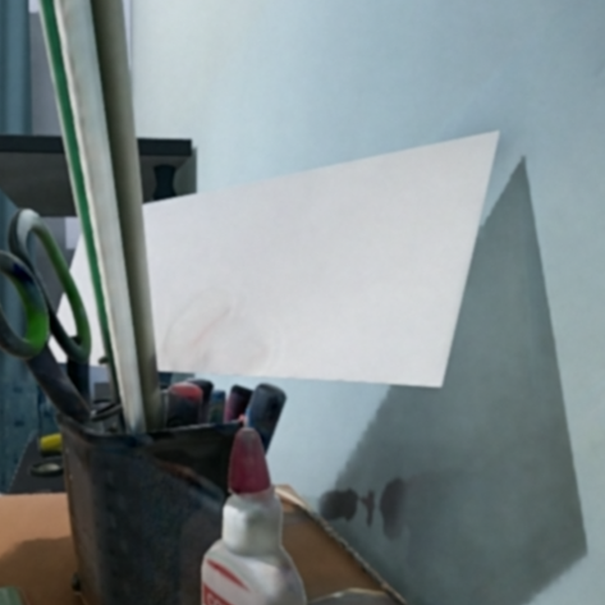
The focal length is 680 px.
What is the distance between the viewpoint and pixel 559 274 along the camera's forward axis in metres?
0.261

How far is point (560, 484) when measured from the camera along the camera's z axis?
257 millimetres

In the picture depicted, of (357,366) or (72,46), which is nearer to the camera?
(72,46)

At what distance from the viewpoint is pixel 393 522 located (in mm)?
377

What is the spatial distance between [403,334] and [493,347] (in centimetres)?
4.9

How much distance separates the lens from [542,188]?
271mm

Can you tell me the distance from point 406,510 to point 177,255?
0.185m

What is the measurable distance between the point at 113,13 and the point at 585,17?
16.4 cm

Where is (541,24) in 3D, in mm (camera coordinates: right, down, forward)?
(82, -99, 274)

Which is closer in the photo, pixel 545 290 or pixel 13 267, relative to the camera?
pixel 545 290

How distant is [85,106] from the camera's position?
0.543 feet

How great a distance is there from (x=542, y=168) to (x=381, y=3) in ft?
0.585

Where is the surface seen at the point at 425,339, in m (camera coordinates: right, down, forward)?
(0.042, 0.014, 0.260)

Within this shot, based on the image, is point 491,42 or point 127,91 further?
point 491,42

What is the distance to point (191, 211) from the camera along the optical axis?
1.282 feet

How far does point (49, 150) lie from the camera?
0.889m

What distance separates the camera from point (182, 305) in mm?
363

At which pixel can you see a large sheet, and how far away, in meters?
(264,260), 0.335 meters
